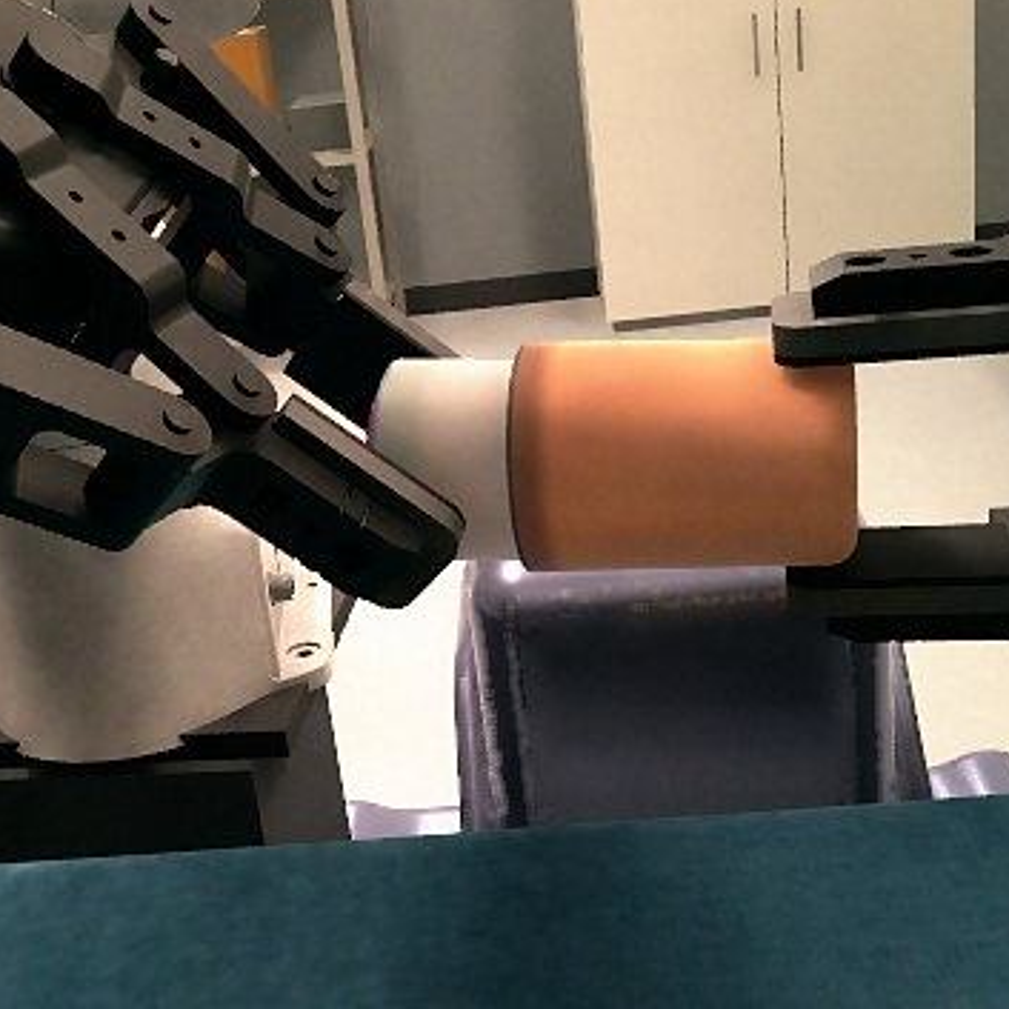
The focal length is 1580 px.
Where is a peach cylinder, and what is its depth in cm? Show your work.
Location: (598, 490)
Endpoints: (506, 455), (856, 455)
Apparent span = 856 - 506 = 350 px
True span ≈ 5.5 cm
Depth = focal length × true span / apparent span = 1580 × 5.5 / 350 = 24.8 cm
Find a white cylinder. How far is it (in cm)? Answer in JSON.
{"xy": [441, 435], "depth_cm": 26.5}
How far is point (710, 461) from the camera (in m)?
0.25
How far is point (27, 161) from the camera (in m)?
0.24
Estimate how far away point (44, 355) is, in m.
0.23
